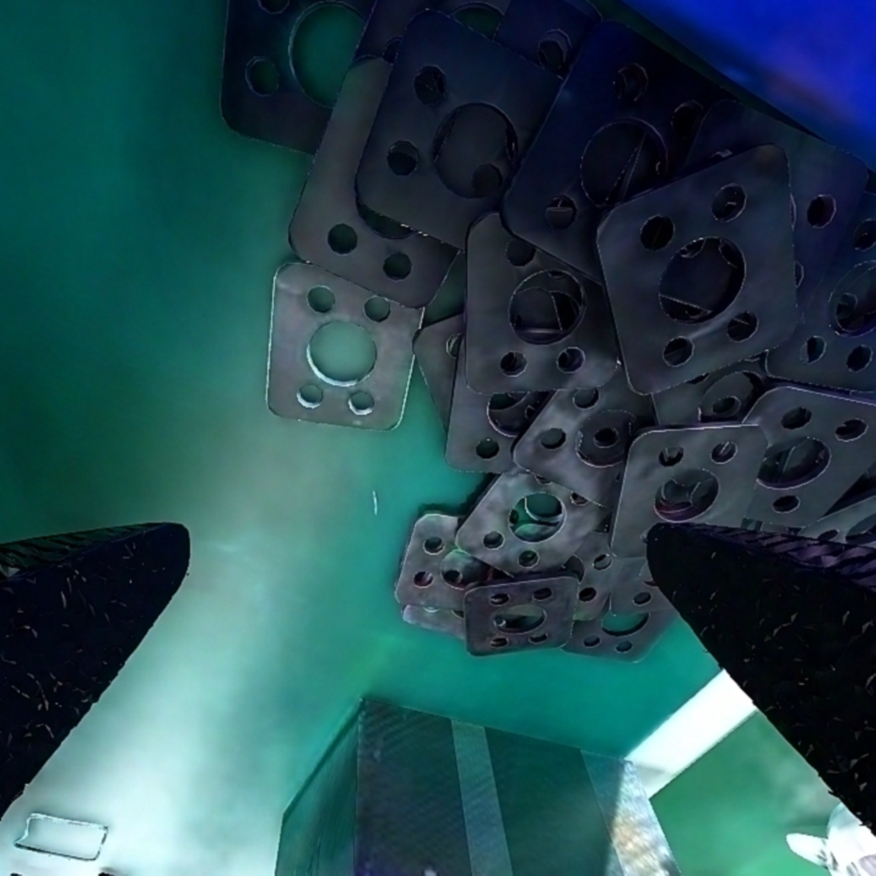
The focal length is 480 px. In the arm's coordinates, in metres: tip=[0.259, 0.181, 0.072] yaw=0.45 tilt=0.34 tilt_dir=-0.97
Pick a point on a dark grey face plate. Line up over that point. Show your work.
Dark grey face plate: pixel (465, 535)
Where the gripper would land: (402, 394)
Offset right in the picture ≈ 0.026 m
Offset up in the picture ≈ -0.063 m
Picture right, in the arm's axes = (cos(yaw), sin(yaw)) = (cos(0.45), sin(0.45)) = (0.900, 0.435)
Picture up, in the arm's axes = (-sin(yaw), cos(yaw)) = (-0.435, 0.900)
Move = offset right × picture right + offset up × picture up = 0.026 × (0.900, 0.435) + (-0.063) × (-0.435, 0.900) = (0.051, -0.045) m
Target = tip + move = (0.259, 0.181) + (0.051, -0.045) = (0.310, 0.136) m
Length of the move = √(0.051² + (-0.045)²) = 0.068 m
Lined up before moving (within 0.02 m)? 0.068 ≥ 0.02, so no
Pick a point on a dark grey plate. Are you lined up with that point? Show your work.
Dark grey plate: pixel (553, 614)
Where the gripper would land: (402, 394)
Offset right in the picture ≈ 0.069 m
Offset up in the picture ≈ -0.109 m
Picture right, in the arm's axes = (cos(yaw), sin(yaw)) = (cos(0.45), sin(0.45)) = (0.900, 0.435)
Picture up, in the arm's axes = (-sin(yaw), cos(yaw)) = (-0.435, 0.900)
Move = offset right × picture right + offset up × picture up = 0.069 × (0.900, 0.435) + (-0.109) × (-0.435, 0.900) = (0.110, -0.068) m
Target = tip + move = (0.259, 0.181) + (0.110, -0.068) = (0.369, 0.113) m
Length of the move = √(0.110² + (-0.068)²) = 0.129 m
Lined up (within 0.02 m)? 0.129 ≥ 0.02, so no
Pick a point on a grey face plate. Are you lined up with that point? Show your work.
Grey face plate: pixel (384, 333)
Where the gripper would land: (402, 394)
Offset right in the picture ≈ -0.006 m
Offset up in the picture ≈ 0.024 m
Picture right, in the arm's axes = (cos(yaw), sin(yaw)) = (cos(0.45), sin(0.45)) = (0.900, 0.435)
Picture up, in the arm's axes = (-sin(yaw), cos(yaw)) = (-0.435, 0.900)
Move = offset right × picture right + offset up × picture up = -0.006 × (0.900, 0.435) + 0.024 × (-0.435, 0.900) = (-0.016, 0.019) m
Target = tip + move = (0.259, 0.181) + (-0.016, 0.019) = (0.243, 0.200) m
Length of the move = √((-0.016)² + 0.019²) = 0.025 m
Lined up (within 0.02 m)? 0.025 ≥ 0.02, so no
